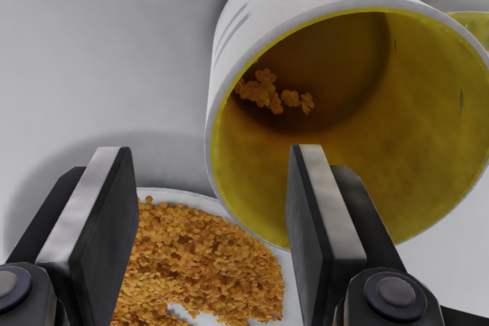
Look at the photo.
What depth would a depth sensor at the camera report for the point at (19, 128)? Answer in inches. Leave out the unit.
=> 8.8
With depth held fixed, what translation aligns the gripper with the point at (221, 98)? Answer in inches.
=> 0.1 right, 0.4 up
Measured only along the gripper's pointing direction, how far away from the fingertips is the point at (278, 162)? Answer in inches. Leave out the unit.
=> 2.9
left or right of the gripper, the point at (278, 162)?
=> right
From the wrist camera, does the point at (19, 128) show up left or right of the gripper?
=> left
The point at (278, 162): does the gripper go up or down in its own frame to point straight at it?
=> down
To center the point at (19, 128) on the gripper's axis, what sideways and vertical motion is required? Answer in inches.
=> 4.1 left, 1.8 down
